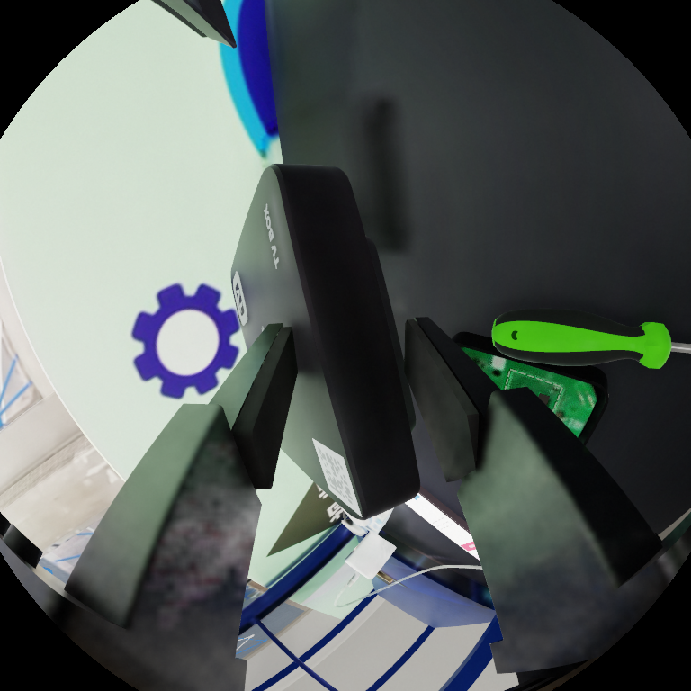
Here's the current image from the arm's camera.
> Work out how far the black box @ (326, 267) is from the white charging cable @ (355, 574). (in centimetres)
Looks like 46.6 cm.
> What's the distance to point (556, 339) from the camera position in centimetres?
Roughly 10.3 cm from the viewpoint.
> Find which of the white charger plug @ (364, 551) and the black box @ (326, 267) lies farther from the camera.
That's the white charger plug.
> Depth to the screwdriver @ (563, 345), please. (in centimetres)
It's 10.1 cm away.
> Is point (361, 364) or is the white charging cable @ (355, 574) the farther one from the camera?
It's the white charging cable @ (355, 574).
